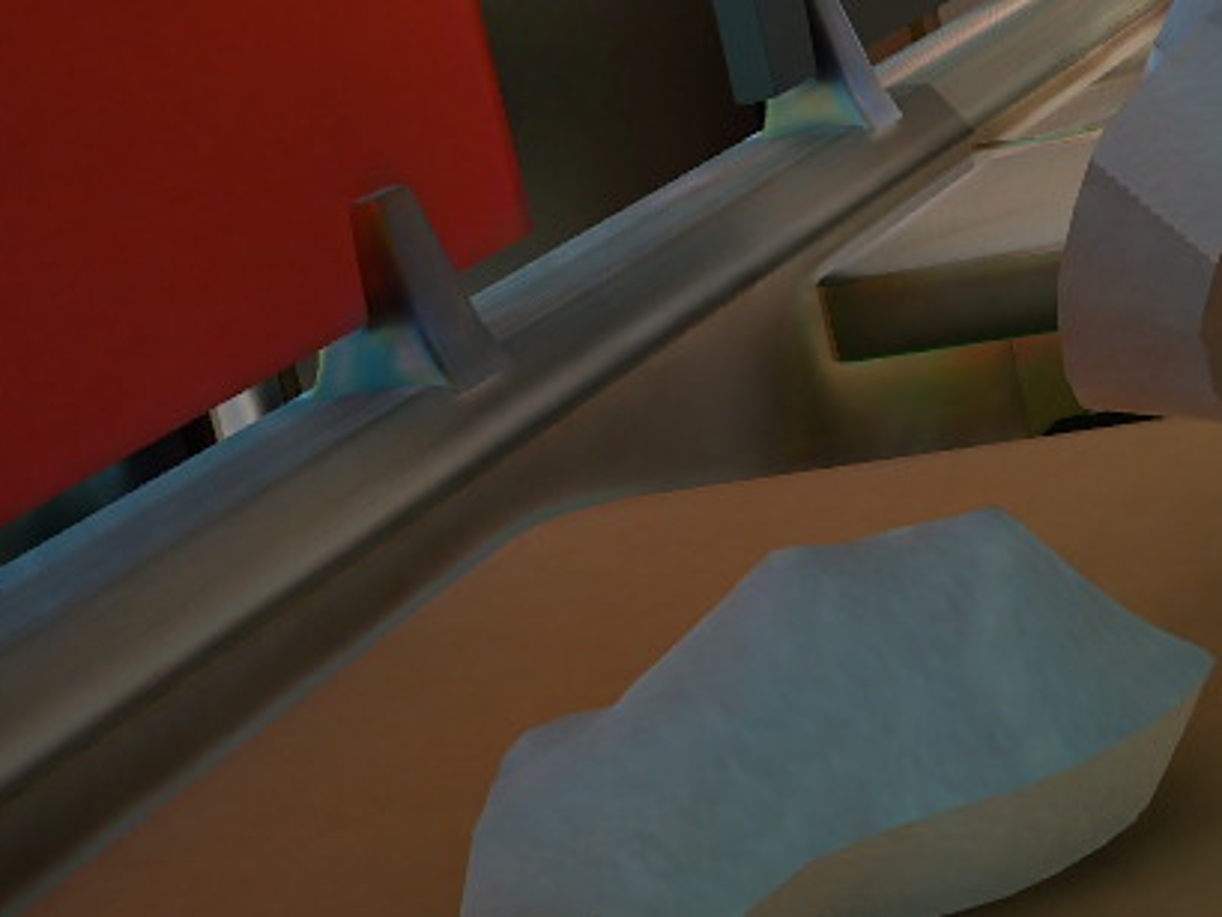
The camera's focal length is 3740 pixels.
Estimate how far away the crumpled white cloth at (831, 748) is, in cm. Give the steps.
True size ≈ 16.6 cm
Edge pixels: (463, 901), (1140, 620)
Size in the image = sqrt((1140 - 463)^2 + (901 - 620)^2) = 733 px
Depth = focal length * true size / size in the image = 3740 * 16.6 / 733 = 84.7 cm
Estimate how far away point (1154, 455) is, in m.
1.221
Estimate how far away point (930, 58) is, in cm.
203.6
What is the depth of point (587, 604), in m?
1.192
